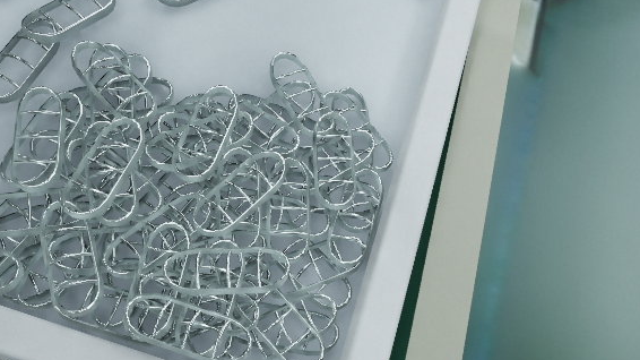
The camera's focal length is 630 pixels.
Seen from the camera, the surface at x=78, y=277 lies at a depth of 29 centimeters.
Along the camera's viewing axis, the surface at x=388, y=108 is 36 centimeters out.
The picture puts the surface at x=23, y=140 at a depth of 32 centimeters.
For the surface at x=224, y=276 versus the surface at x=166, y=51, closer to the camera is the surface at x=224, y=276.
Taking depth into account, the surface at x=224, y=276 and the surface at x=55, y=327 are 7 centimeters apart.
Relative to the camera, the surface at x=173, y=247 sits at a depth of 30 centimeters.
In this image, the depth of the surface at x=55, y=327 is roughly 28 centimeters.
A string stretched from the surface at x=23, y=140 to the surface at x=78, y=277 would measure 8 centimeters.
